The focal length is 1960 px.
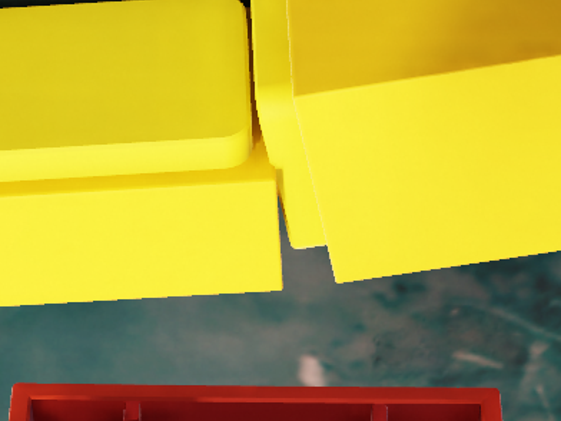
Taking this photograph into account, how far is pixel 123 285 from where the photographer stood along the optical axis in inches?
9.45

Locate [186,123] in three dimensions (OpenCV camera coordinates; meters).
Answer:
(-0.011, -0.010, 0.229)

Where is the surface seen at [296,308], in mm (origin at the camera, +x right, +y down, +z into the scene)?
(2, 15, 292)

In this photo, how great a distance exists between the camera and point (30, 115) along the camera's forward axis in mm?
231

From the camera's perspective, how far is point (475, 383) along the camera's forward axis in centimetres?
30.7

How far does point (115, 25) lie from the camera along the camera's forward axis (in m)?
0.242

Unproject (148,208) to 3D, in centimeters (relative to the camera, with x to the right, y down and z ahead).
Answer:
(-1.6, 0.0, 23.0)

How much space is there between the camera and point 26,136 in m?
0.228

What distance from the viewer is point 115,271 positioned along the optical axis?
0.781ft

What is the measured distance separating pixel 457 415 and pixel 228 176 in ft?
0.339

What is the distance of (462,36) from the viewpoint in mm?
221

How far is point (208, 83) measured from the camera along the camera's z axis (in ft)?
0.765

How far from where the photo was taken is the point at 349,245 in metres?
0.236
